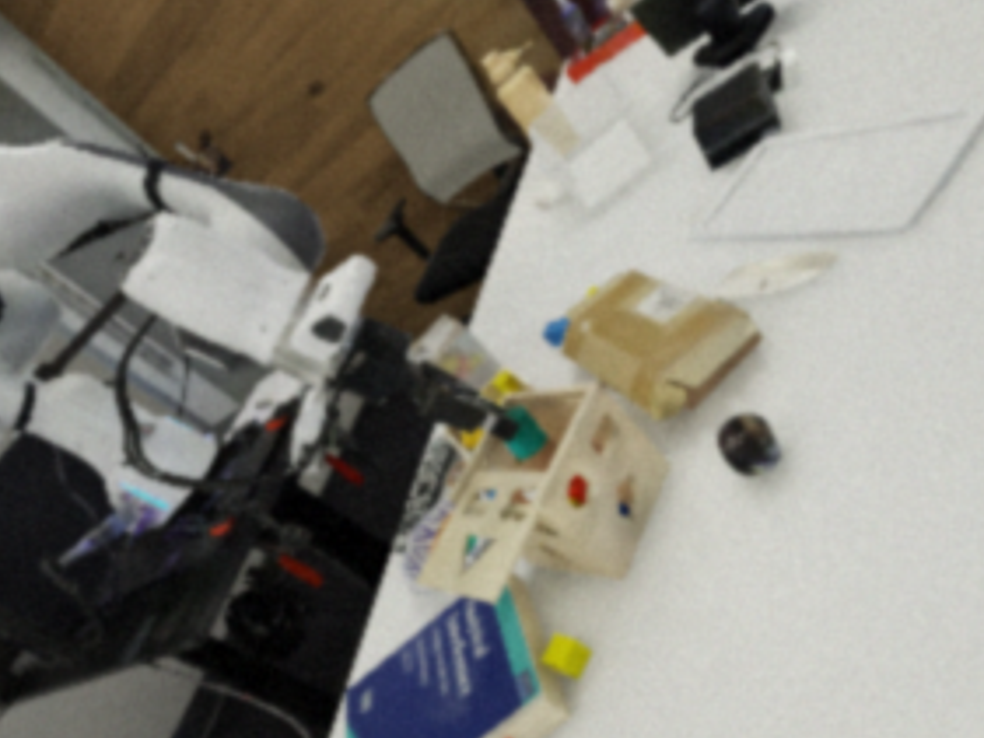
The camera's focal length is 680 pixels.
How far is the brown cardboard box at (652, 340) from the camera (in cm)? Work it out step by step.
True size ≈ 15.2 cm
Edges: (617, 391), (688, 290)
Apparent size = √((688 − 617)² + (391 − 290)²) = 123 px
Distance from the camera = focal length × true size / apparent size = 680 × 15.2 / 123 = 84.0 cm
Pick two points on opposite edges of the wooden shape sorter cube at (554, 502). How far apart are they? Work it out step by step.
True size ≈ 19.4 cm
Edges: (466, 466), (640, 537)
Apparent size = √((640 − 466)² + (537 − 466)²) = 188 px
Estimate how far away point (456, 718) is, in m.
0.64
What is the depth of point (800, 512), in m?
0.59
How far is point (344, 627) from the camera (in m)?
2.39
